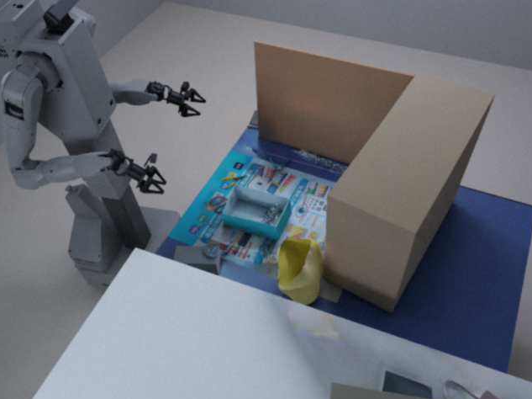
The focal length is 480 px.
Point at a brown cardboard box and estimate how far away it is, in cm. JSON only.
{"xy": [440, 135], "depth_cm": 165.9}
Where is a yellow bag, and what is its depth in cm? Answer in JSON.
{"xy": [296, 258], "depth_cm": 196.4}
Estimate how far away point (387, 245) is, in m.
1.535
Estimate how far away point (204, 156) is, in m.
3.545
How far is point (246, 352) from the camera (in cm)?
158.5
